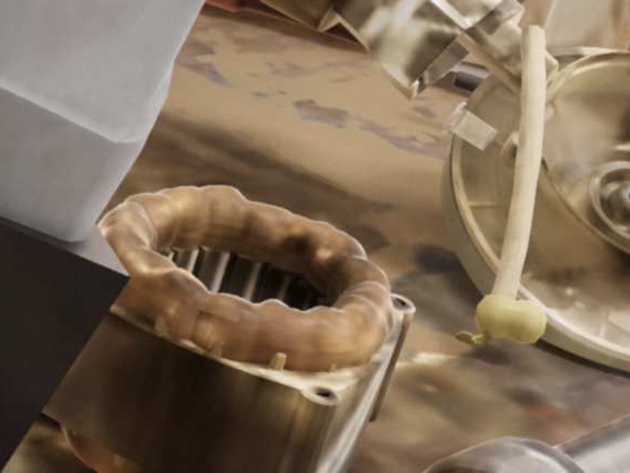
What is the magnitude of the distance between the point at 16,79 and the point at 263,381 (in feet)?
0.849

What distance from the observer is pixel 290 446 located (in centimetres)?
61.0

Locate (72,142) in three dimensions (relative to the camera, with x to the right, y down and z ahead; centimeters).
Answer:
(-3.3, -1.3, 36.2)

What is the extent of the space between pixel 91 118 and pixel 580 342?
42.7cm

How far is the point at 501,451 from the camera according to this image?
595 millimetres

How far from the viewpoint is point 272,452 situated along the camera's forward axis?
0.613 m

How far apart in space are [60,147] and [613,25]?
2.282 feet

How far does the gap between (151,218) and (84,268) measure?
0.902 ft

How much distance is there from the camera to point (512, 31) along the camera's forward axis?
80.2cm

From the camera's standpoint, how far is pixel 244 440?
0.612m

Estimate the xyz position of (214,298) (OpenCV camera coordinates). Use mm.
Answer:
(-23, 14, 609)

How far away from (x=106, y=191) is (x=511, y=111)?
459 mm

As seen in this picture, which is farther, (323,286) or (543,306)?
(543,306)

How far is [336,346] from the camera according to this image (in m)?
0.615

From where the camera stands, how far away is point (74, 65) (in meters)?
0.359

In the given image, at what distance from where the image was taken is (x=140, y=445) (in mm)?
618

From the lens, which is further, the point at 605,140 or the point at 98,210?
the point at 605,140

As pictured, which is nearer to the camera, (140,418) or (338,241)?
(140,418)

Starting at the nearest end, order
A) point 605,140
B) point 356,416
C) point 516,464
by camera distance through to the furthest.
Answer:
1. point 516,464
2. point 356,416
3. point 605,140

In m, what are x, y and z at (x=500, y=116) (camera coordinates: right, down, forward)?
(0.057, -0.037, 0.816)

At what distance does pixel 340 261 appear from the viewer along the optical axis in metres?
0.652

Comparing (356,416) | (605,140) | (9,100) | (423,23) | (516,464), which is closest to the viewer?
(9,100)

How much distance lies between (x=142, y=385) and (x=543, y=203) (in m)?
0.201
